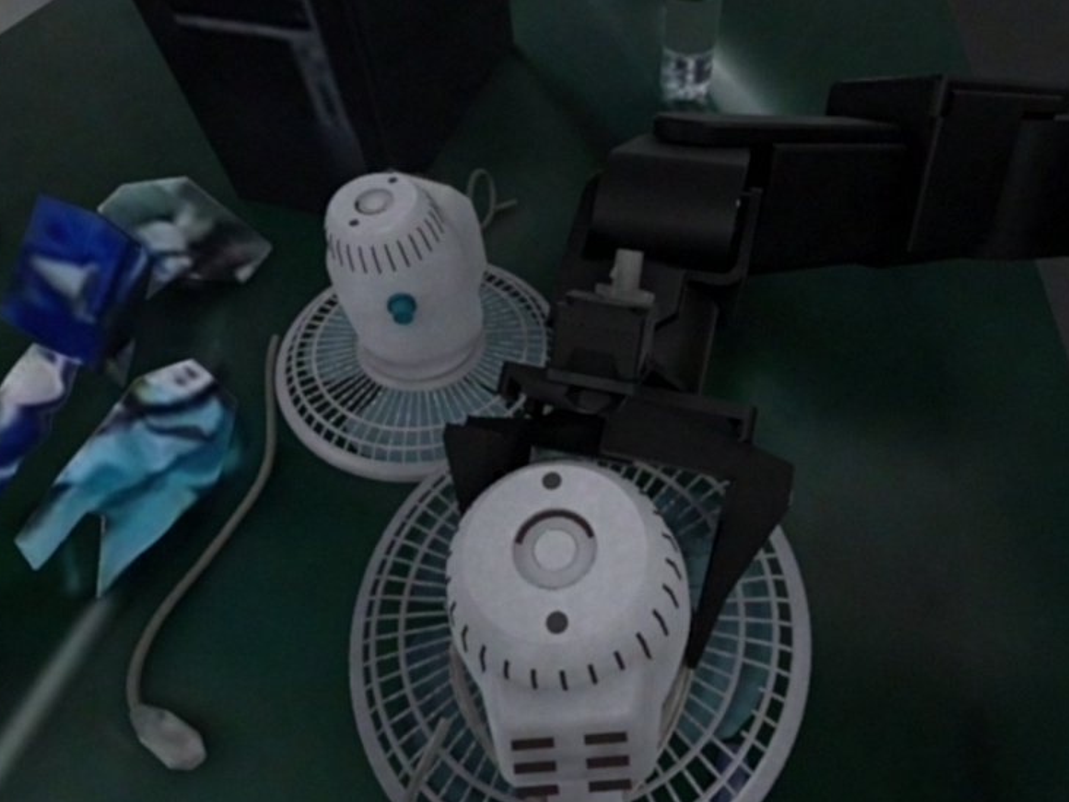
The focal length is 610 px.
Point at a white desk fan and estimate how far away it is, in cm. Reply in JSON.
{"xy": [568, 688], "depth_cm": 17.3}
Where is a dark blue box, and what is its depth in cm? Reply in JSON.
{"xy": [79, 253], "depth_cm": 49.5}
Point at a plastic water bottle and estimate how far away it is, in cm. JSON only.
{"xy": [701, 25], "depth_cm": 70.3}
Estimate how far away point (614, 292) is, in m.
0.173
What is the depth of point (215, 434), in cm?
47.0
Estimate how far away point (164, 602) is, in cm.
39.2
